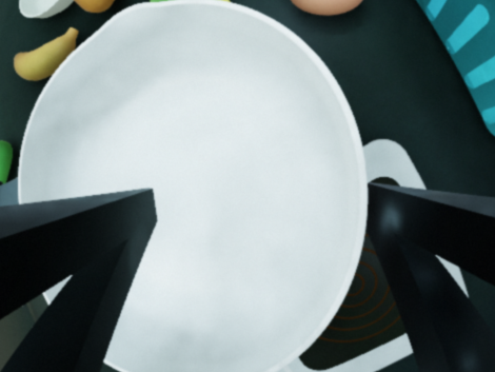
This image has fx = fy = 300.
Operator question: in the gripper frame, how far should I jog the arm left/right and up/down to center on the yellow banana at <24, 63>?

22.8cm left, 2.6cm up

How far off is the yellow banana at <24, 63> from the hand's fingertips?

29.8cm

